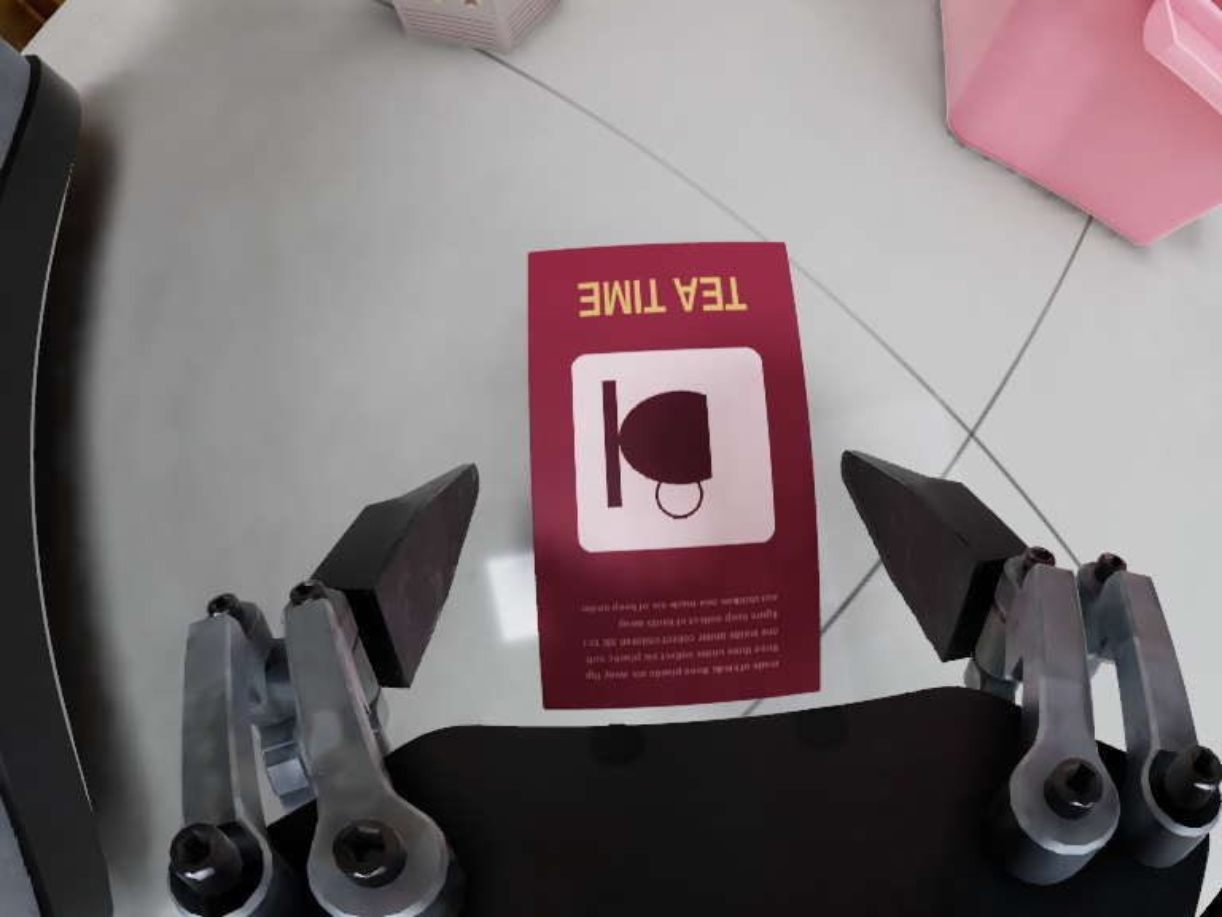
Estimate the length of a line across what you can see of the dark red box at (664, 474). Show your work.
Physical size ≈ 6.1 cm
Edges: (531, 481), (812, 467)
Size in the image = √((812 - 531)² + (481 - 467)²) = 281 px
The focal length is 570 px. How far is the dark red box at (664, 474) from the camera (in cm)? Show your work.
Depth = focal length × physical size / size in the image = 570 × 6.1 / 281 = 12.4 cm
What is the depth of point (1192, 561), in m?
0.180
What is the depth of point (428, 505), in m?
0.098
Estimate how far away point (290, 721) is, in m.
0.068
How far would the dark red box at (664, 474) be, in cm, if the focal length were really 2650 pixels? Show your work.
Depth = focal length × physical size / size in the image = 2650 × 6.1 / 281 = 57.5 cm
